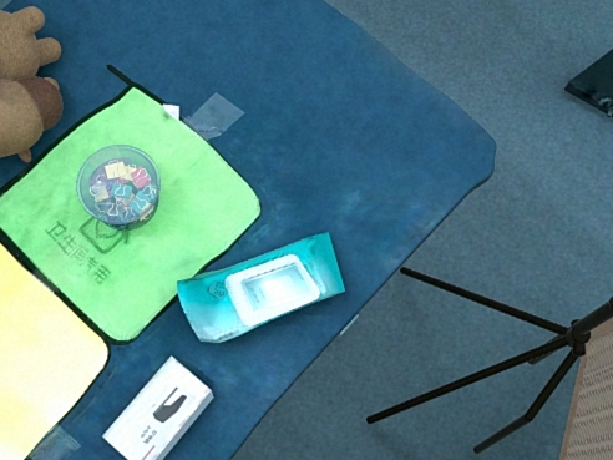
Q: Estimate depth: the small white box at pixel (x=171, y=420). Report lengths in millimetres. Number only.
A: 992
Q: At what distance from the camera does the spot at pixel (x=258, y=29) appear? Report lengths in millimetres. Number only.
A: 1233
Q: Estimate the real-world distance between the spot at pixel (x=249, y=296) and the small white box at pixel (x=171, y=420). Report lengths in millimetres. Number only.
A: 188
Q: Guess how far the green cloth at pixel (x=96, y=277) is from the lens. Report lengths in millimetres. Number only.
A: 1099
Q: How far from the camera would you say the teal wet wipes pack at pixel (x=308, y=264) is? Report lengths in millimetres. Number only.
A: 1081
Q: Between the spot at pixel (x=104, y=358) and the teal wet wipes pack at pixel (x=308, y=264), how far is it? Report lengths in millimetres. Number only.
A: 298
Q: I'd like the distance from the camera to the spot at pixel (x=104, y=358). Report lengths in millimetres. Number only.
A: 1064
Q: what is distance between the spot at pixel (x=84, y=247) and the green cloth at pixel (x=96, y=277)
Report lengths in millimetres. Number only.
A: 47
